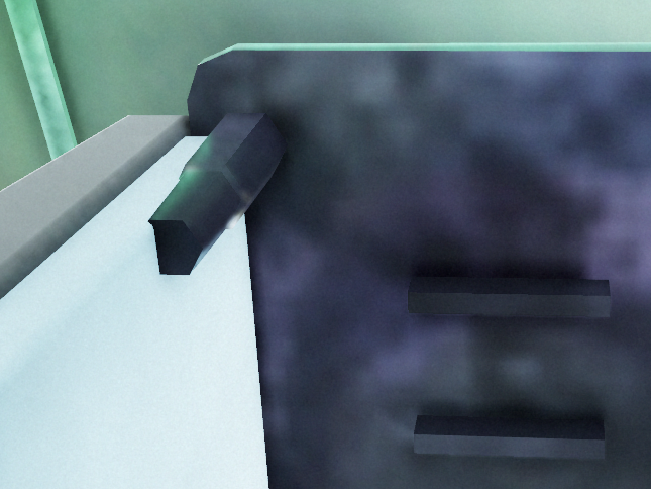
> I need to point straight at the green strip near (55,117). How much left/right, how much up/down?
Roughly 5.1 cm left and 0.3 cm up.
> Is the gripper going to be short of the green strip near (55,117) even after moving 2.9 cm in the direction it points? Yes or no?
yes
